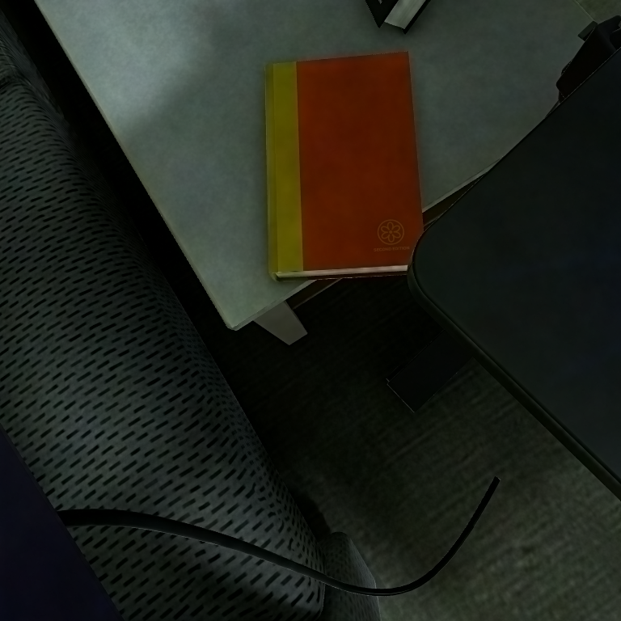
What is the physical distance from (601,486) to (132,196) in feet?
3.81

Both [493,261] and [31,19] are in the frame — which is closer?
[493,261]

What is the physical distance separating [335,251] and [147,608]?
1.373 feet

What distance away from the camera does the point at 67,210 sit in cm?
57.3

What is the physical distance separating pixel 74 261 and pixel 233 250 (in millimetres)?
213

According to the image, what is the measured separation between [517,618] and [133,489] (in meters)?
0.76

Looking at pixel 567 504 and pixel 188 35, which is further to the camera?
pixel 567 504

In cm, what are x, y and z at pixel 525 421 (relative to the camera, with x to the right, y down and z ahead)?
(42.6, 22.1, 85.9)

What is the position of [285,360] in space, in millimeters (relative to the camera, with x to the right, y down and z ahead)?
(-54, 105, 918)

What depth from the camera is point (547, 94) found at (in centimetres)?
49.9

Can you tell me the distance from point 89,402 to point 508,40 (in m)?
0.65

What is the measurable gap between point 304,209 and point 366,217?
0.215 feet

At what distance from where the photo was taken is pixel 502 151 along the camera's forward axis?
0.49 meters

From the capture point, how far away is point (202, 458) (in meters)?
0.49

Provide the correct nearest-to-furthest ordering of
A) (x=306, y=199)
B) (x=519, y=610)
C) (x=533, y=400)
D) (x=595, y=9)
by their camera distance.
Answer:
1. (x=533, y=400)
2. (x=306, y=199)
3. (x=519, y=610)
4. (x=595, y=9)

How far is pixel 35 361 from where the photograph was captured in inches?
19.86

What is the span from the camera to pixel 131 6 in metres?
0.57

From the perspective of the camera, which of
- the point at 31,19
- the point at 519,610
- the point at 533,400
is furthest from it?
the point at 31,19

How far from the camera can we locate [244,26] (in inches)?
21.53

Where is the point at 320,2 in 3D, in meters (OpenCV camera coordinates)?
(0.013, -0.386, 0.544)

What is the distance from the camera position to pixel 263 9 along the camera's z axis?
0.55 m

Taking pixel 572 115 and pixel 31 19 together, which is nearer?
pixel 572 115

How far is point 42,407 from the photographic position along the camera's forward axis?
1.616 feet
